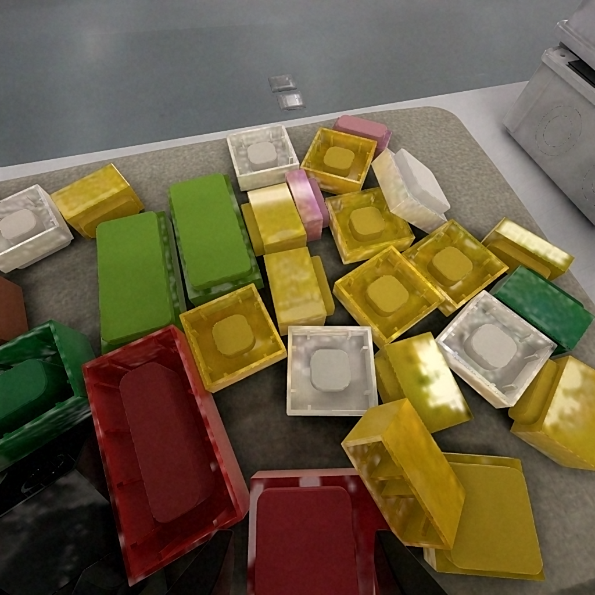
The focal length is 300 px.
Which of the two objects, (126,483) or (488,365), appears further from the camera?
(488,365)

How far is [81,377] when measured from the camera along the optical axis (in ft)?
0.335

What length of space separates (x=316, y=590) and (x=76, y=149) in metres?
1.725

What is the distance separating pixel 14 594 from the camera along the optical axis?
0.082 m

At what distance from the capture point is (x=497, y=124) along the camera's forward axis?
257mm

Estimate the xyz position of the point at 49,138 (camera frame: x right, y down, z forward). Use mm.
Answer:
(-1107, -708, 1334)

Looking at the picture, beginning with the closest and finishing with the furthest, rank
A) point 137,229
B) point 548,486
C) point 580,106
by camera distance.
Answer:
point 548,486
point 137,229
point 580,106

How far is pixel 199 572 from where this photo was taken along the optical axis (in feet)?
0.208

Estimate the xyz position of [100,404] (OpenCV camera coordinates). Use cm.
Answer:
(-6.4, 3.5, 9.8)

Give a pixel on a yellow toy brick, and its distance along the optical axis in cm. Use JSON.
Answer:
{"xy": [413, 483], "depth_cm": 7.7}

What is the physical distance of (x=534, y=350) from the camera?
120 mm

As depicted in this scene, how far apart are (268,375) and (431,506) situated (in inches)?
2.69

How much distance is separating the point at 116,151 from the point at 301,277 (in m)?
0.223

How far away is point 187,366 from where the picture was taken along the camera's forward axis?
0.100 metres

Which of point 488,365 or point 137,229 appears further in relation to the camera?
point 137,229

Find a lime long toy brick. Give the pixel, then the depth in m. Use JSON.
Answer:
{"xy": [205, 260], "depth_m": 0.128}

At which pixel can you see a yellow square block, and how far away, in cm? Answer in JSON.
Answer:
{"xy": [455, 273], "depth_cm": 12.7}

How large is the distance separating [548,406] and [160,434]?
0.129 metres

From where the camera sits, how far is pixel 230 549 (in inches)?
2.90

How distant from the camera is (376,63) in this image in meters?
1.557

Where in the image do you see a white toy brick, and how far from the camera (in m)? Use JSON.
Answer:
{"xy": [510, 352], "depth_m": 0.113}
